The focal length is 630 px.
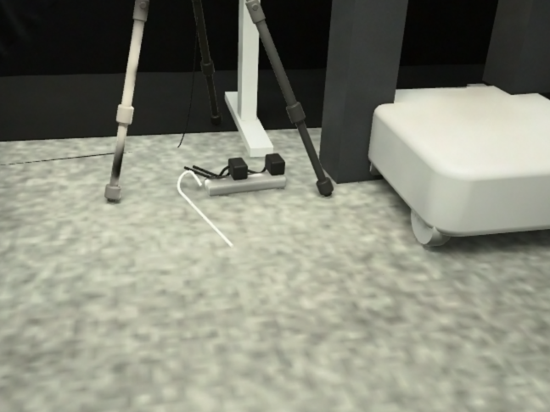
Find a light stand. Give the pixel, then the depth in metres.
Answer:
[324, 184], 1.630 metres

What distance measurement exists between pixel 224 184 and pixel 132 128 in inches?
21.25

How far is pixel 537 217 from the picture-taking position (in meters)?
1.404

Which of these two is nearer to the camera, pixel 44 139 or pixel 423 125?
pixel 423 125

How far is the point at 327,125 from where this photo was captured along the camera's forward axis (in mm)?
1747

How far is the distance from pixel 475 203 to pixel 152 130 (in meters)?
1.077

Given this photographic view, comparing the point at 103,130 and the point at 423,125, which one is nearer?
the point at 423,125

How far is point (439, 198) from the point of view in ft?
4.459

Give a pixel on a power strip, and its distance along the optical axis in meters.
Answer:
[246, 180], 1.660 meters

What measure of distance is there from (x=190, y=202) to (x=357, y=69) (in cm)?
53.8

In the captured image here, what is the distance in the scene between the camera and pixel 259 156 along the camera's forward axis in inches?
73.13

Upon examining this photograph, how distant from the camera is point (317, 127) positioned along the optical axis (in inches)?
82.50

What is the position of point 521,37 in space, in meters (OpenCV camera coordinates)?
(0.659, -0.451, 1.695)

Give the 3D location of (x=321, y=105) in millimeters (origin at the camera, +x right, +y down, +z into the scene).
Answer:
(168, -366, 2282)

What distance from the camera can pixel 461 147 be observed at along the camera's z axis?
1414mm

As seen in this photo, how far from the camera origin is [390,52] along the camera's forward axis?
5.203 ft

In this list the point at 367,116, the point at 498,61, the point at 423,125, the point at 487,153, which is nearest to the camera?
the point at 487,153

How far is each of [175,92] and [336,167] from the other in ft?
2.917

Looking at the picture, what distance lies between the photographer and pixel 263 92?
2.383 metres
